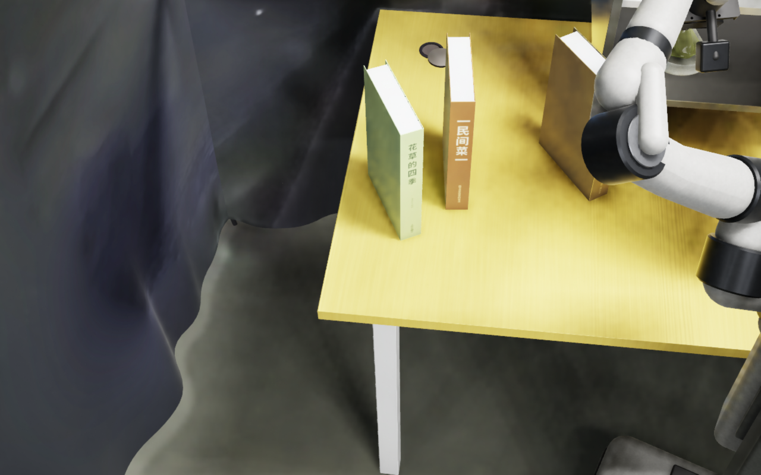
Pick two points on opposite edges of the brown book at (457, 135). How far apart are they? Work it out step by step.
Actual size: about 30.8 cm
Endpoints: (455, 209), (462, 37)
Size in pixels = sqrt((462 - 455)^2 + (209 - 37)^2) = 172 px
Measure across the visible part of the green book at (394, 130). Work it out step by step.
Actual size: about 30.1 cm
Endpoints: (392, 71), (399, 239)
Size in pixels = sqrt((399 - 392)^2 + (239 - 71)^2) = 168 px
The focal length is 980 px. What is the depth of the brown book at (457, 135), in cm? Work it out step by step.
Distance = focal length * actual size / size in pixels = 980 * 30.8 / 172 = 175.5 cm
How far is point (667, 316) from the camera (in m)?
1.620
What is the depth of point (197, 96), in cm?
228.3
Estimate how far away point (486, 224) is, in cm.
175.0
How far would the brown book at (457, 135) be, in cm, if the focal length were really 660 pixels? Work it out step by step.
Distance = focal length * actual size / size in pixels = 660 * 30.8 / 172 = 118.2 cm
